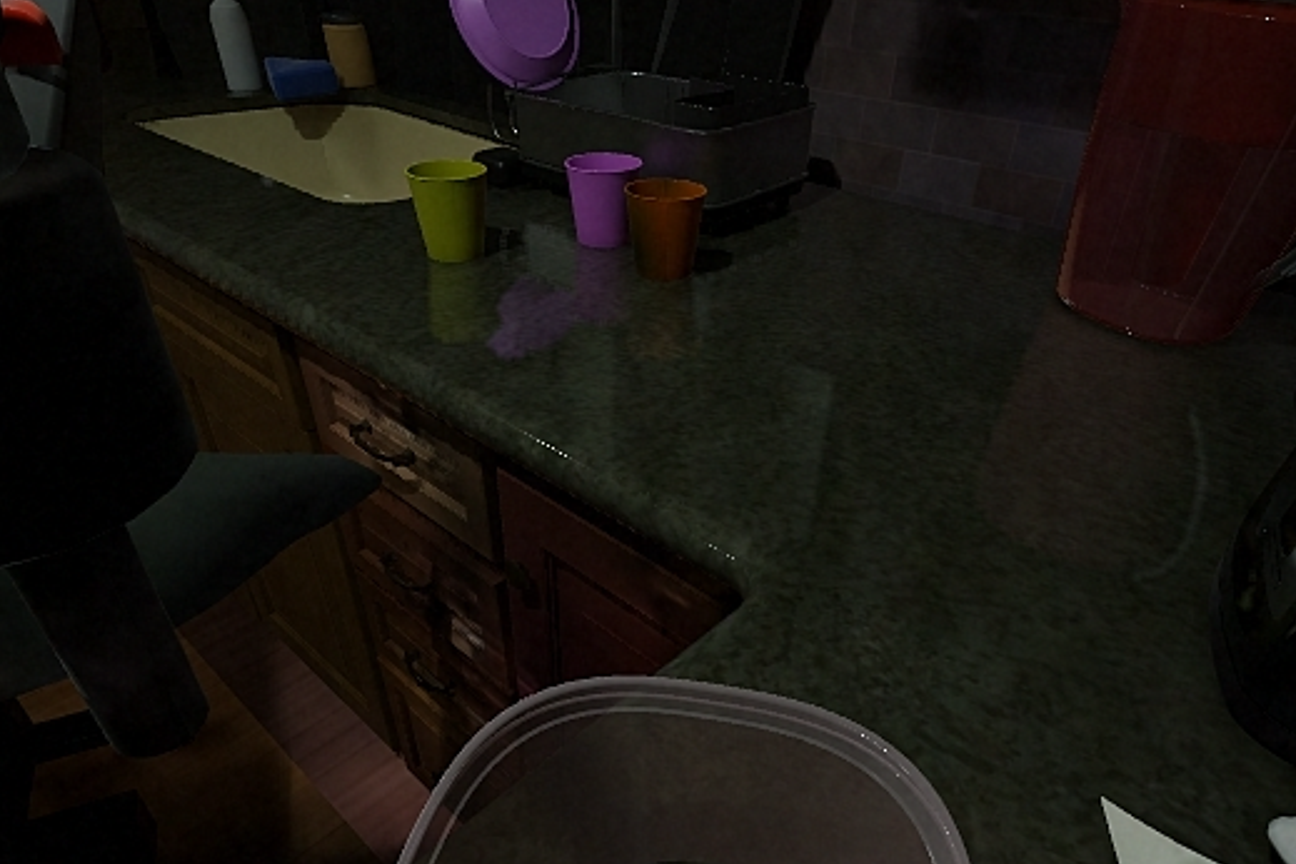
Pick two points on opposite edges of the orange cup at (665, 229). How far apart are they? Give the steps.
Actual size ≈ 10.8 cm
Edges: (665, 179), (665, 282)
Size in pixels = 282 - 179 = 103 px
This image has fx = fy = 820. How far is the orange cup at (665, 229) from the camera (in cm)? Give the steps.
Distance from the camera = focal length × actual size / size in pixels = 820 × 10.8 / 103 = 86.0 cm
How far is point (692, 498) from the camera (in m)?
0.538
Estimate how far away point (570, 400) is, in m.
0.639
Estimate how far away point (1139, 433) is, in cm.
61.2
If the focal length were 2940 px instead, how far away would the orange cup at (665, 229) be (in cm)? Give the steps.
Distance from the camera = focal length × actual size / size in pixels = 2940 × 10.8 / 103 = 308.3 cm
